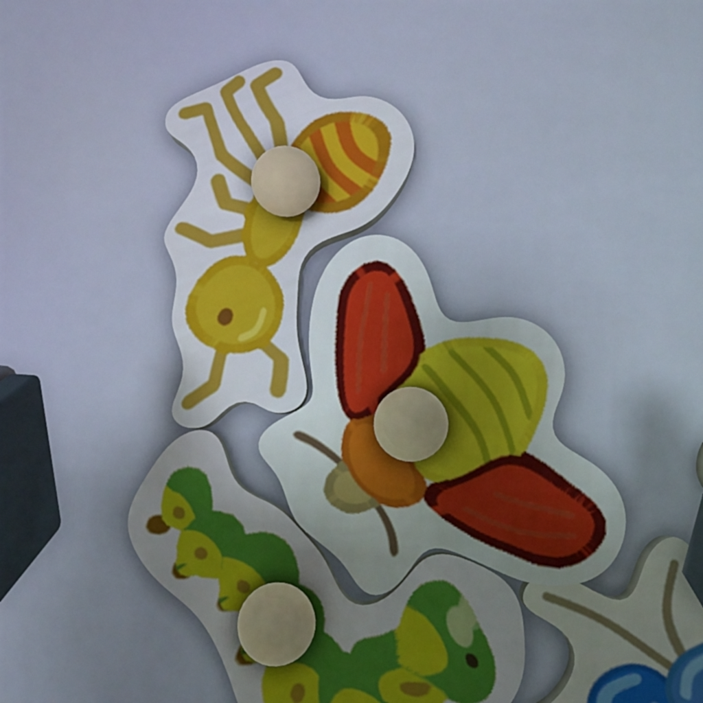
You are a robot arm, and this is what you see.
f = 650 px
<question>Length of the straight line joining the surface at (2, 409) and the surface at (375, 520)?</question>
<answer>Estimated: 65 millimeters.</answer>
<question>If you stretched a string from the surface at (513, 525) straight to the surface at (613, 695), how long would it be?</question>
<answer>roughly 31 millimeters</answer>
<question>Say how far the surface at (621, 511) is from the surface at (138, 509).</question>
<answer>Approximately 84 millimeters.</answer>
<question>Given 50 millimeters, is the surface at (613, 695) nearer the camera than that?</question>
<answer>No</answer>
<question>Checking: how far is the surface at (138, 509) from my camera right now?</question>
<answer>It's about 116 millimeters away.</answer>
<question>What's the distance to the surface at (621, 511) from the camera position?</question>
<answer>Estimated at 113 millimeters.</answer>
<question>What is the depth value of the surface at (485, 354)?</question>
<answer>Depth: 118 millimeters.</answer>
